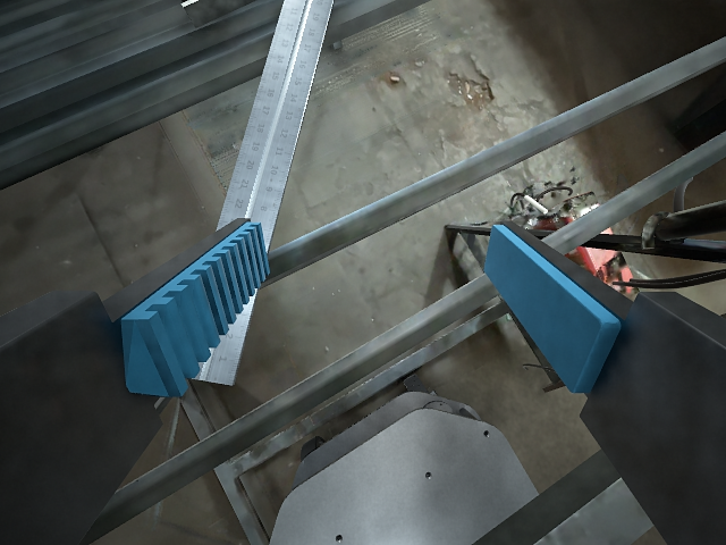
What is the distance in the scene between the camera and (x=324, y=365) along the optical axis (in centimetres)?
98.5

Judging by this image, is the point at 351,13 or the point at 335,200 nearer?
the point at 351,13

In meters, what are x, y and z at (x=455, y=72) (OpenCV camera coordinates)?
(0.385, -0.815, 1.157)

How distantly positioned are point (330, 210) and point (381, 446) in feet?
2.514

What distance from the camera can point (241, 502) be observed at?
0.823 metres

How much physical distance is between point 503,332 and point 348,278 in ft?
1.890

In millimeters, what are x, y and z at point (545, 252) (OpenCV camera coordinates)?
(42, -5, 63)

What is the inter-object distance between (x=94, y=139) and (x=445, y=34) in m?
1.457

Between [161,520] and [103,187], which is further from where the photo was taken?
[103,187]

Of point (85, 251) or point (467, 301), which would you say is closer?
point (467, 301)

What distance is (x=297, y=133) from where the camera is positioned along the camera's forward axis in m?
0.150

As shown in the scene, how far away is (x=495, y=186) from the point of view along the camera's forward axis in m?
1.078

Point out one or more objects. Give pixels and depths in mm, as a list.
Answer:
- combination square (294, 67): 155 mm

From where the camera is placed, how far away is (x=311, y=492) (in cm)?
55.8

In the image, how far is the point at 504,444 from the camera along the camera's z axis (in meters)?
0.564

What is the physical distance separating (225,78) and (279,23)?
0.041 metres

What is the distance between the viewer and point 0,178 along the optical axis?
0.529ft

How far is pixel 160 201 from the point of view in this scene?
108.0 centimetres
